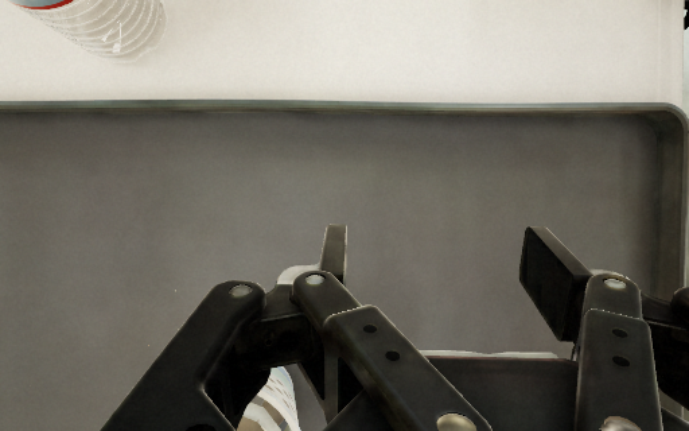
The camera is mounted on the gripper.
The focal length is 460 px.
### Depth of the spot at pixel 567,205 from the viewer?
13.3 in

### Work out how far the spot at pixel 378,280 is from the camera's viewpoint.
13.2 in

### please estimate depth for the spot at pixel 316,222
13.2 in

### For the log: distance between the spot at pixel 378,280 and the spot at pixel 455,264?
2.3 in

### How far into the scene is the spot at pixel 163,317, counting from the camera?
13.2 in

